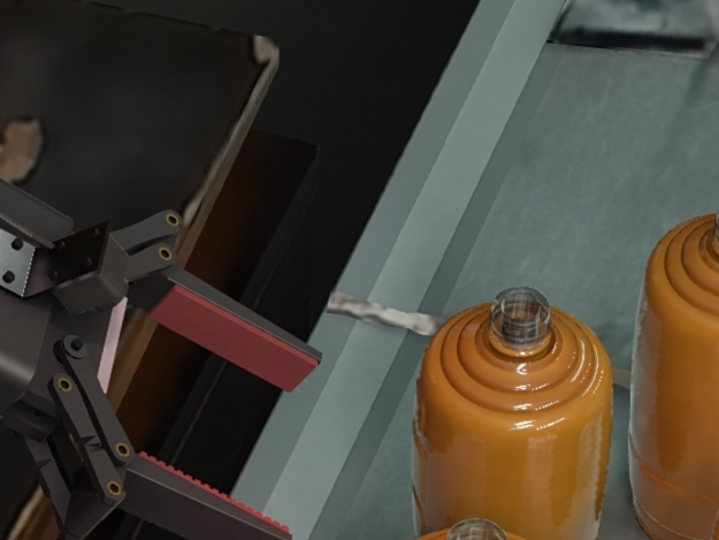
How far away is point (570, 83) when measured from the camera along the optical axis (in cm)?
188.2

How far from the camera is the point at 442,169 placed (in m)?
1.81

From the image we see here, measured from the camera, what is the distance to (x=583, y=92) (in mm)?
1876

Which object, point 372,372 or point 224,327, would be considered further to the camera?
point 372,372

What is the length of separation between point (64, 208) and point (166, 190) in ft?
0.20

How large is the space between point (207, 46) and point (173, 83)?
0.04 metres

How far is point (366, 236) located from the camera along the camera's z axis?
1766 mm

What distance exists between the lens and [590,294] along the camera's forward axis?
5.784 feet

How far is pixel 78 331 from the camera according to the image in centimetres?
134.6

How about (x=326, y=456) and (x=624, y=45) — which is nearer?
(x=326, y=456)

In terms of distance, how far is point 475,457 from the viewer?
4.890 feet

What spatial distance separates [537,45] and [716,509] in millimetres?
389

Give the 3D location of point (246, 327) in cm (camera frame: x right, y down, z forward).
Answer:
(-4.6, 2.3, 140.3)

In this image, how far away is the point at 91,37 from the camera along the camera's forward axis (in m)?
2.18

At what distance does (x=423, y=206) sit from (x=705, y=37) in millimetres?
218

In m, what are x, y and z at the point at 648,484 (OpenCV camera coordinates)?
(0.134, 0.099, 1.610)

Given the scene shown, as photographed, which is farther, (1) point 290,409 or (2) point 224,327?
(1) point 290,409

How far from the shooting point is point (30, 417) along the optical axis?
1.33 m

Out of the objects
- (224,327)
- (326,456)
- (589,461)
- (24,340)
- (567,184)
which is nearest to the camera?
(24,340)

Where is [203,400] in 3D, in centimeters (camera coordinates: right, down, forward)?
(-9.7, 8.1, 215.0)

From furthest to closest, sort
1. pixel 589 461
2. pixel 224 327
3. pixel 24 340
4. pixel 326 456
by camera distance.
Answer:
1. pixel 326 456
2. pixel 589 461
3. pixel 224 327
4. pixel 24 340

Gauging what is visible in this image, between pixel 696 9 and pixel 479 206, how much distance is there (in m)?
0.20

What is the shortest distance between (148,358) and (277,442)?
1.564 ft
